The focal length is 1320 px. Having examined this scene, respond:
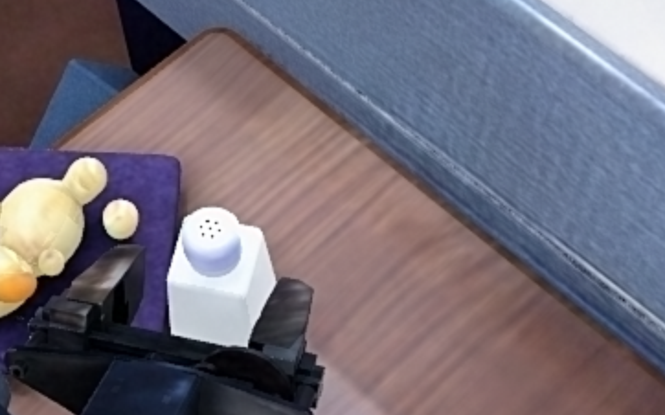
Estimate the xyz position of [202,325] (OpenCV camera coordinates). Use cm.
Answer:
(-4.8, 4.4, 48.3)

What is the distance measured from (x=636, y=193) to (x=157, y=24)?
13.14 inches

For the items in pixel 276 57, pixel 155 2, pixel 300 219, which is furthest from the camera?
pixel 155 2

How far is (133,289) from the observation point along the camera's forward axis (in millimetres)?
458

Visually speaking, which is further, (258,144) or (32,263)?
(258,144)

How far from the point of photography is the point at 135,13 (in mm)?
720

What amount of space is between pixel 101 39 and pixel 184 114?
90.0cm

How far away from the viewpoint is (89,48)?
4.682ft

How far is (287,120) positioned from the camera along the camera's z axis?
563 millimetres

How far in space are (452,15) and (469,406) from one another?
0.146 metres

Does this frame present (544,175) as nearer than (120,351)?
No

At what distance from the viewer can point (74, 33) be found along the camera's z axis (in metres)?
1.437

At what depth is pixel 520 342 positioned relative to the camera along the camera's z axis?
1.679 ft

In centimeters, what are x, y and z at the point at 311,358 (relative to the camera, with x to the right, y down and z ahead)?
(-0.7, 4.9, 42.6)

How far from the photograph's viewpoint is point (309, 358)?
426mm

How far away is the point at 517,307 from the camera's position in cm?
51.9

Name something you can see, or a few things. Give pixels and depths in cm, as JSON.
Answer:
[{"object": "yellow duck", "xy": [54, 208], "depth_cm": 49.4}]

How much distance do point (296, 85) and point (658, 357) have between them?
18.9 cm
